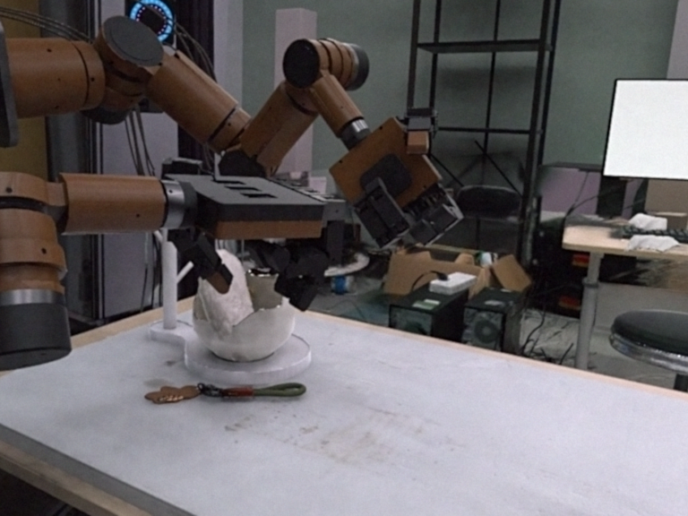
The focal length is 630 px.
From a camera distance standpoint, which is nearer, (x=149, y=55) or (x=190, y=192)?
(x=190, y=192)

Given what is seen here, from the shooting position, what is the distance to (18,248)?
1.440ft

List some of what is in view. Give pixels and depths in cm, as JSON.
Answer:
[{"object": "white stand", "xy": [199, 359], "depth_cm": 79.9}, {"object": "keychain", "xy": [187, 393], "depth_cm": 71.9}]

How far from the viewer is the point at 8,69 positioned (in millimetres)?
932

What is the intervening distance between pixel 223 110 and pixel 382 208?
1.457ft

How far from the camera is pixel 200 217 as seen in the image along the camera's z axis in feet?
1.860

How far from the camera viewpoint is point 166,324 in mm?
899

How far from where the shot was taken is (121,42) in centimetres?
111.2

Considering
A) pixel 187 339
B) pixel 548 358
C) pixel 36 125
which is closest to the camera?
pixel 187 339

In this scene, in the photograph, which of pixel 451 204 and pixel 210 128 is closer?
pixel 451 204

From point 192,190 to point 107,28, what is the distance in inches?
27.83

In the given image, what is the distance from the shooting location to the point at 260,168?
115.2 centimetres

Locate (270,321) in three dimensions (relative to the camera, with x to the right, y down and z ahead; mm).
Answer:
(-90, 78, 768)

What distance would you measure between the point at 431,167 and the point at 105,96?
653 millimetres

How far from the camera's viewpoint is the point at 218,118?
1150mm

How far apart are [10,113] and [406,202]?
2.059 feet

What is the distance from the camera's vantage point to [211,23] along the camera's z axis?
5.999 feet

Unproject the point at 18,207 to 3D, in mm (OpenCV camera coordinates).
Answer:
(-245, -38, 458)
